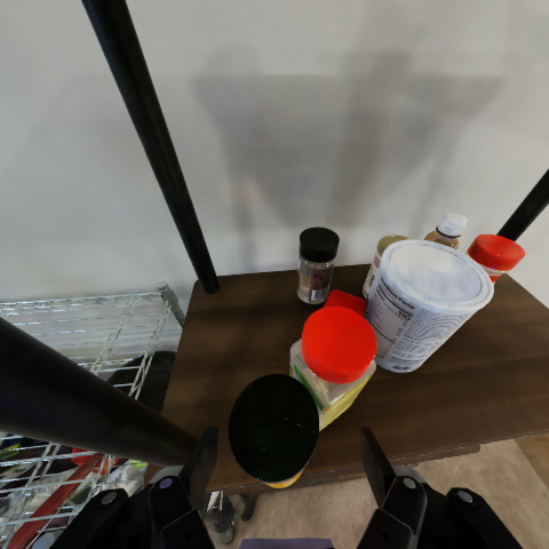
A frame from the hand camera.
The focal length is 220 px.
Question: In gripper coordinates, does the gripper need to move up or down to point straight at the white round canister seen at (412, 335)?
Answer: up

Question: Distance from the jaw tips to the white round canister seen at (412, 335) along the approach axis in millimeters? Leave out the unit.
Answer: 78

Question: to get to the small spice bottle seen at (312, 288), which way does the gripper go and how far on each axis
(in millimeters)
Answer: right: 35, up: 95, forward: 184

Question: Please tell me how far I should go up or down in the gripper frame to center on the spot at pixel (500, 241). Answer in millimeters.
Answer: up: 154

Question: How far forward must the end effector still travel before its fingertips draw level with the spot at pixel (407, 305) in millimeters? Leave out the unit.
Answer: 57

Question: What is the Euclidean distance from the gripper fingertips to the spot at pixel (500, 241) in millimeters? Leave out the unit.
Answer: 330

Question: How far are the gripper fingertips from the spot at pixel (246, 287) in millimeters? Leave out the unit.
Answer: 269

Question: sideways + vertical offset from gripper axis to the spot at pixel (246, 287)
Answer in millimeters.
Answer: left: 80, up: 97

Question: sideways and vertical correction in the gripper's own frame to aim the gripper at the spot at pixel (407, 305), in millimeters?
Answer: right: 113, up: 78

